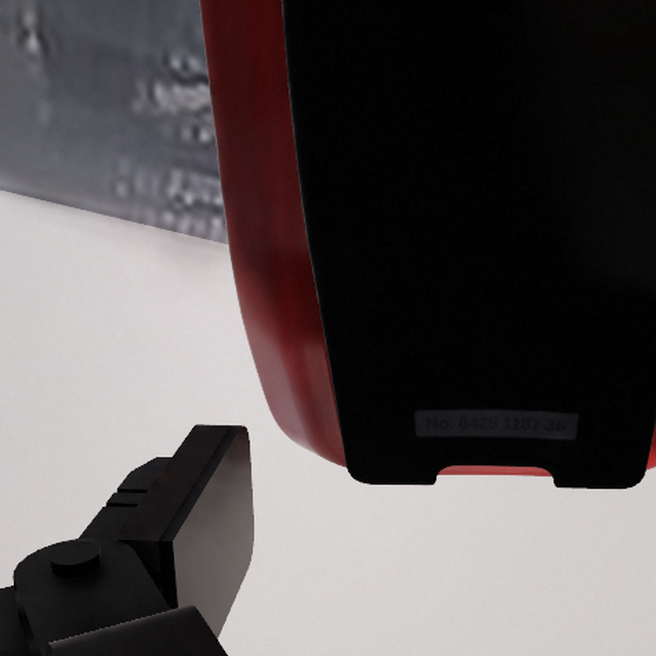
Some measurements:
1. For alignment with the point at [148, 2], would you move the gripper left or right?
Left.
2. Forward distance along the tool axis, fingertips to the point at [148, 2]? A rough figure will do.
About 9 cm.
